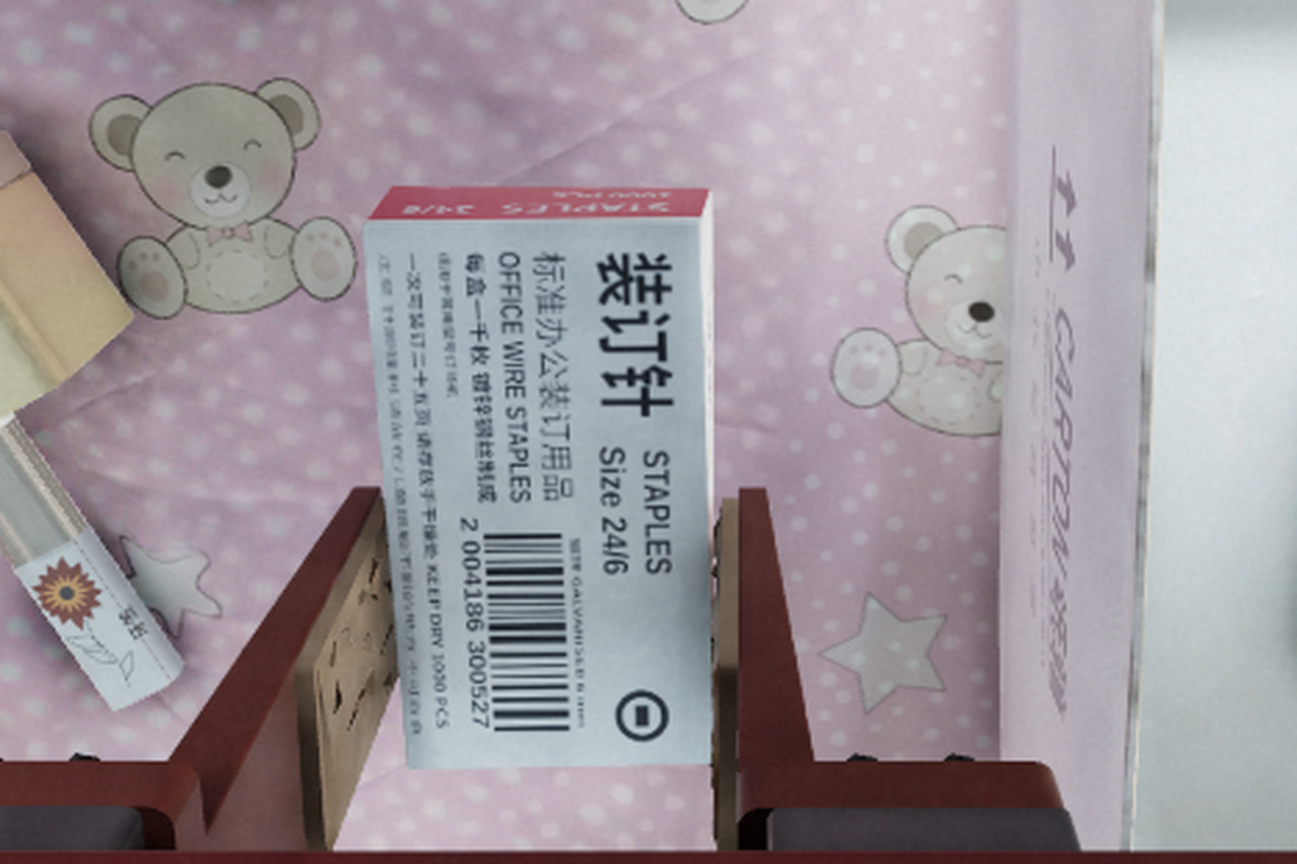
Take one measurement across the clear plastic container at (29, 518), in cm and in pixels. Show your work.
Real size ≈ 2.0 cm
Edges: (28, 591), (99, 541)
Size in pixels = √((99 − 28)² + (591 − 541)²) = 87 px
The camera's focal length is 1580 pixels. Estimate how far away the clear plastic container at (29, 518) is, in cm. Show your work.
Distance = focal length × real size / size in pixels = 1580 × 2.0 / 87 = 36.3 cm
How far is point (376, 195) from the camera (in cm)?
36.6
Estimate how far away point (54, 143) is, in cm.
36.3
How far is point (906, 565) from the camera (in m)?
0.39
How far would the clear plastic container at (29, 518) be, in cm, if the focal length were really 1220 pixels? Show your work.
Distance = focal length × real size / size in pixels = 1220 × 2.0 / 87 = 28.0 cm
